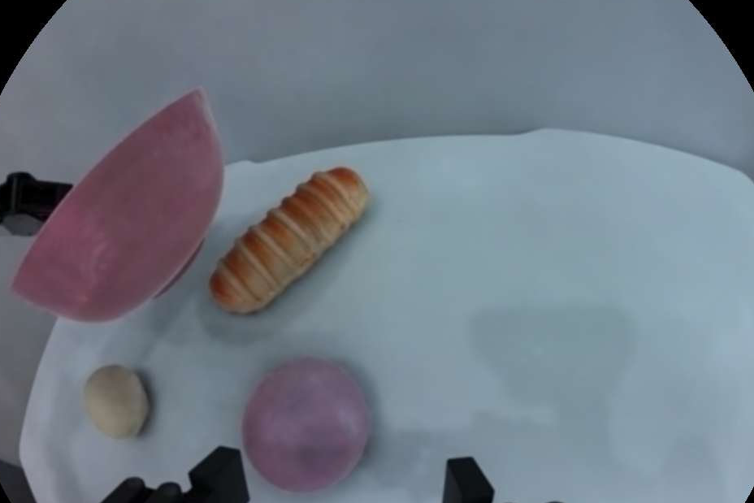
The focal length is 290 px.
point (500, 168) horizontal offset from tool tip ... Right: 0.12 m.
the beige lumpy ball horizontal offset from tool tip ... Left: 0.18 m.
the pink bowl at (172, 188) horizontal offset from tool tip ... Left: 0.07 m.
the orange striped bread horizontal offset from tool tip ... Left: 0.05 m.
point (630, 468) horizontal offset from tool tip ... Right: 0.14 m.
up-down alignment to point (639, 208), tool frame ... Up: 0.13 m.
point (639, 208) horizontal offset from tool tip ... Right: 0.24 m.
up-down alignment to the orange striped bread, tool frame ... Up: 0.08 m.
